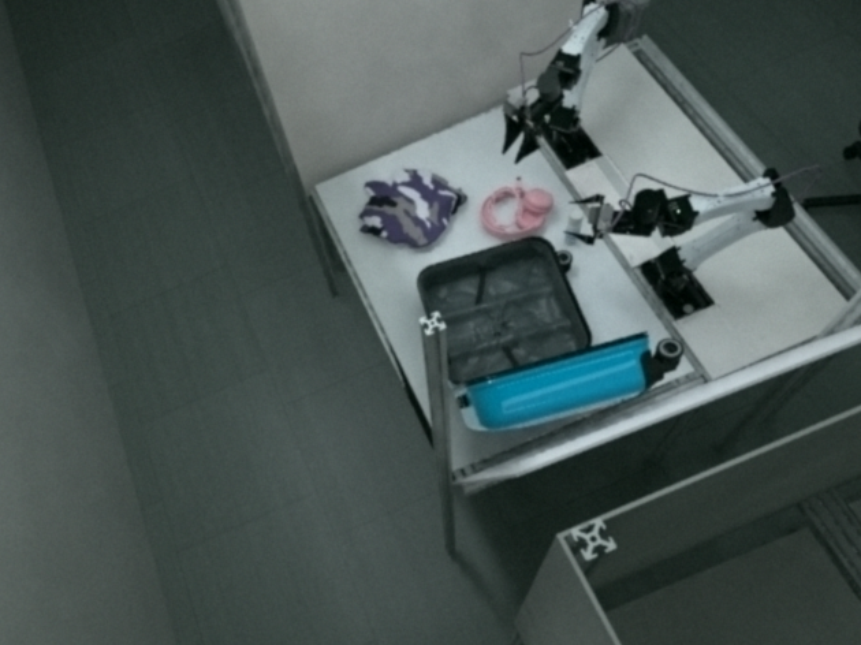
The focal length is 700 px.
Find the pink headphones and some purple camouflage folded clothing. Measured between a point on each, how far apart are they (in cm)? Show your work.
Pink headphones: pixel (535, 211), depth: about 209.6 cm
Purple camouflage folded clothing: pixel (414, 209), depth: about 220.1 cm
Gap in the image plane: about 35.1 cm
Depth gap = 220.1 - 209.6 = 10.5 cm
Total distance = sqrt(gap in the image plane^2 + depth gap^2) = sqrt(35.1^2 + 10.5^2) = 36.6 cm
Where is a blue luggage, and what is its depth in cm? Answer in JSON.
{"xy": [494, 316], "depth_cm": 202.2}
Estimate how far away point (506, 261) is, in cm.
207.0
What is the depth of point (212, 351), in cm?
308.1
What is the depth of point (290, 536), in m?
2.688
